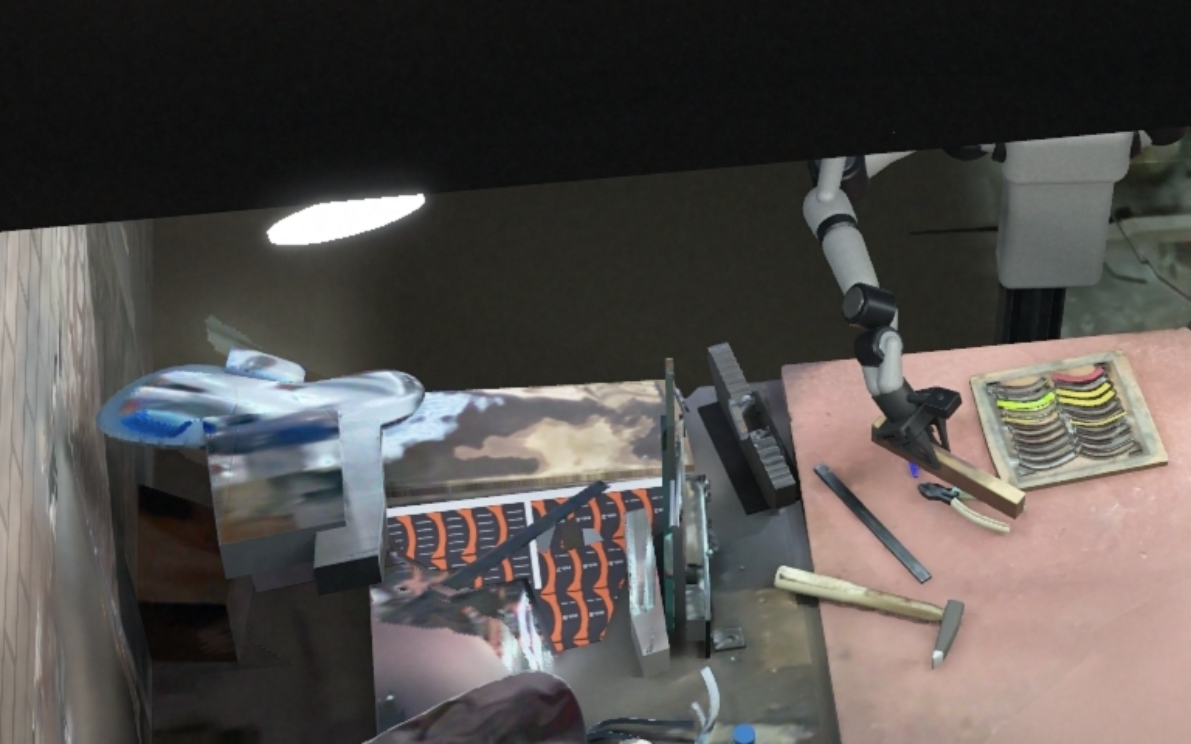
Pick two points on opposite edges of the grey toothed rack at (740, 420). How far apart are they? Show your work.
True span ≈ 10.2 cm
Edges: (713, 443), (770, 416)
Span in the image = sqrt((770 - 713)^2 + (443 - 416)^2) = 63 px
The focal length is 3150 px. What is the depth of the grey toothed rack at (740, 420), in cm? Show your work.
Distance from the camera = focal length * true span / span in the image = 3150 * 10.2 / 63 = 510.0 cm
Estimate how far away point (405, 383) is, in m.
4.855
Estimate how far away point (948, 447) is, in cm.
464.7
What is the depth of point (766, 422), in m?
4.860
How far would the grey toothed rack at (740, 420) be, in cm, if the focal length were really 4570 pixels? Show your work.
Distance from the camera = focal length * true span / span in the image = 4570 * 10.2 / 63 = 739.9 cm
